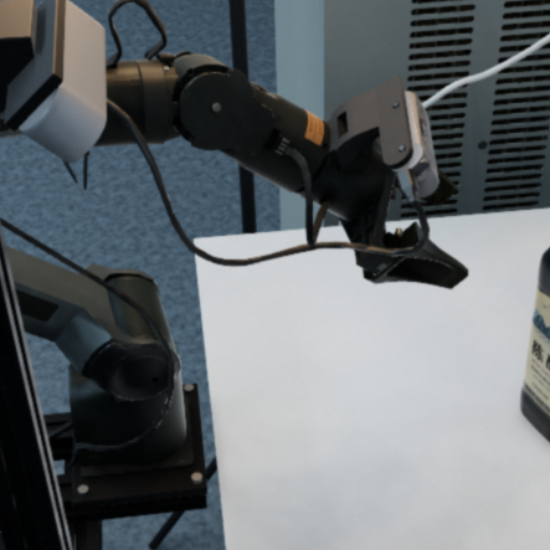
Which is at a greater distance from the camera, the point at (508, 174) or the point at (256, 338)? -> the point at (508, 174)
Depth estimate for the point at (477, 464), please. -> 102.6 cm
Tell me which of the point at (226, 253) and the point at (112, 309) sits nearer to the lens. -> the point at (112, 309)
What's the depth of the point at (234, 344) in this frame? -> 114.9 cm
